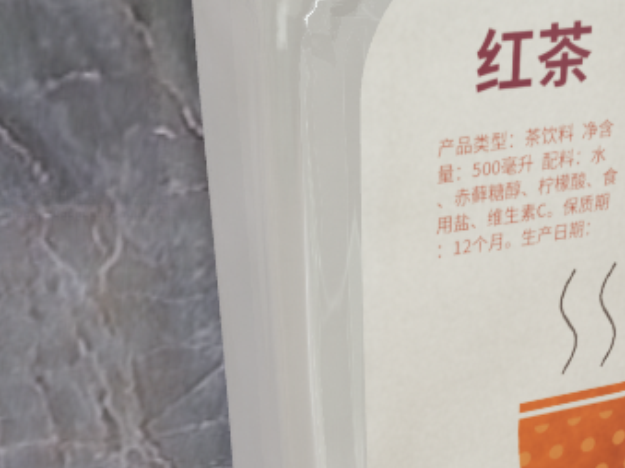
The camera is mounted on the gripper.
The camera's distance to point 469,135 comes out to 0.12 m.
Ranking point 404,439 and point 174,293 by depth, the farther comes out as point 174,293.
The distance between the lens and point 190,306 is 0.19 m.
The straight-line distance between point 63,387 and point 469,135 is 0.10 m.
The camera is separated from point 63,387 by 0.19 m.
